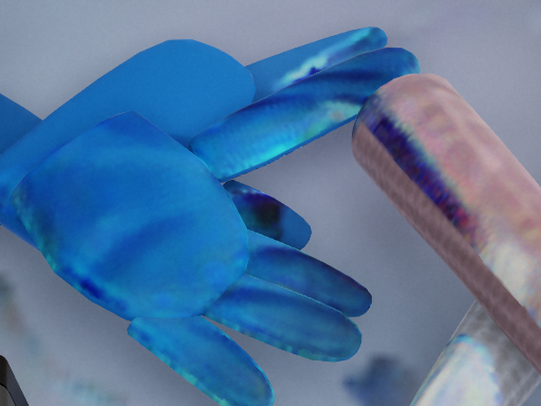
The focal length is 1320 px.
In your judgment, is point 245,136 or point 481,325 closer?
point 481,325

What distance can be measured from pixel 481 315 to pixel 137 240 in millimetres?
136

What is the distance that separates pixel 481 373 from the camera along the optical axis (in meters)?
0.458

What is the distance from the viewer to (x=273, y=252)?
0.523 metres

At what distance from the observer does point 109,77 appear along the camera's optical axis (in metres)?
0.591

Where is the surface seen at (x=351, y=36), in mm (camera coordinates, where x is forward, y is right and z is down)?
(600, 37, -75)

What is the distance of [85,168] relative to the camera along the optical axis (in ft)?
1.750

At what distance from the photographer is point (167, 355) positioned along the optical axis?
19.58 inches

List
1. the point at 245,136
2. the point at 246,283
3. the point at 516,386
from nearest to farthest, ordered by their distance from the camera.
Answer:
1. the point at 516,386
2. the point at 246,283
3. the point at 245,136

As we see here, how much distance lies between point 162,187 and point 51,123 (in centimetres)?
7.5

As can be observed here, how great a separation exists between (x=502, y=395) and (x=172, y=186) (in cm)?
15.7

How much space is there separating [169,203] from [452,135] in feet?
0.380

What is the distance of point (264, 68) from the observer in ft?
1.954

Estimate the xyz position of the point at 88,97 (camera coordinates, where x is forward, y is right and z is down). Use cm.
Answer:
(58.3, -8.0, -4.6)

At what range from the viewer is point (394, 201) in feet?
1.656

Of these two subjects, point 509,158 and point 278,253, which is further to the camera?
point 278,253

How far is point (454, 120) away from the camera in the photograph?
49.6cm
